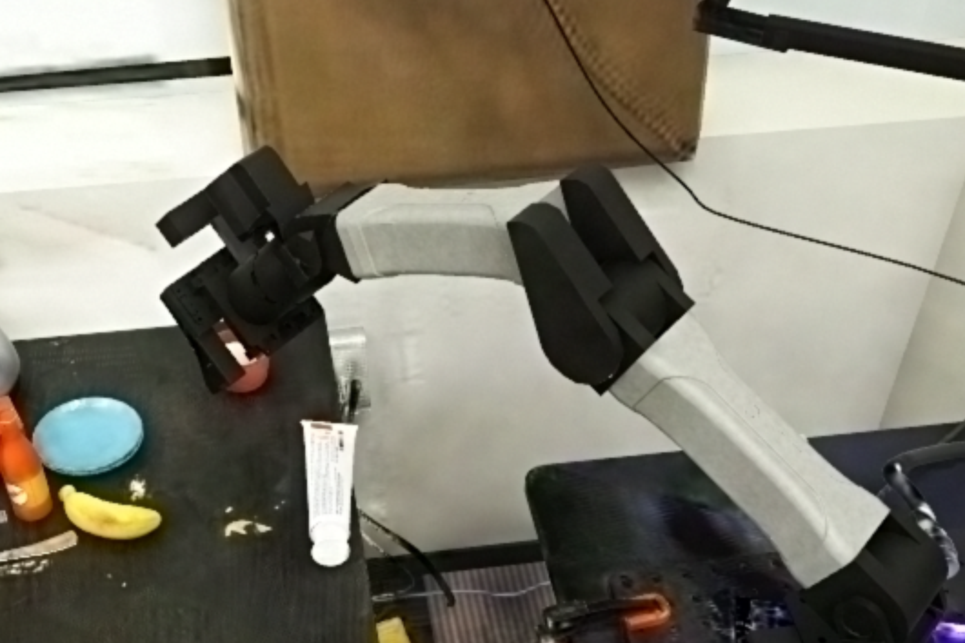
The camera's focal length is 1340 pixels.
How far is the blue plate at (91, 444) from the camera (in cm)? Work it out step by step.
Physical size ≈ 9.9 cm
Edge pixels: (33, 435), (141, 435)
Size in the image = 141 - 33 = 108 px
Distance = focal length * physical size / size in the image = 1340 * 9.9 / 108 = 122.8 cm
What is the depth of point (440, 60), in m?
1.455
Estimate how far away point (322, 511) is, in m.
1.132
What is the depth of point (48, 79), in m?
1.639
